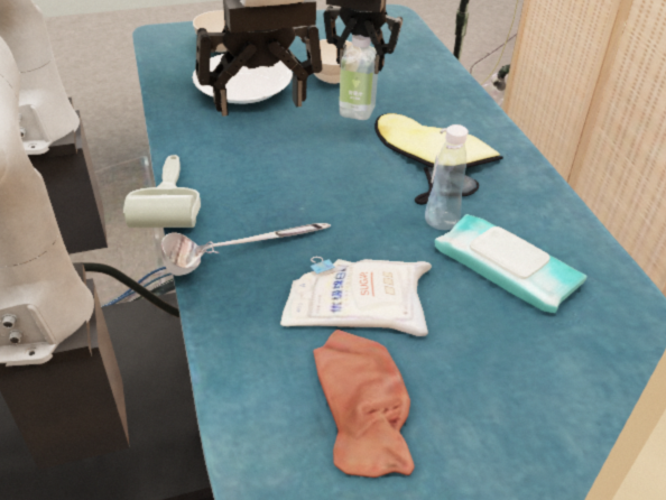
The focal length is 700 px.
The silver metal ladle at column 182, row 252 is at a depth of 109.2 cm.
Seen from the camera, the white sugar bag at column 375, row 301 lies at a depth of 100.6 cm.
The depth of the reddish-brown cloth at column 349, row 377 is 91.0 cm.
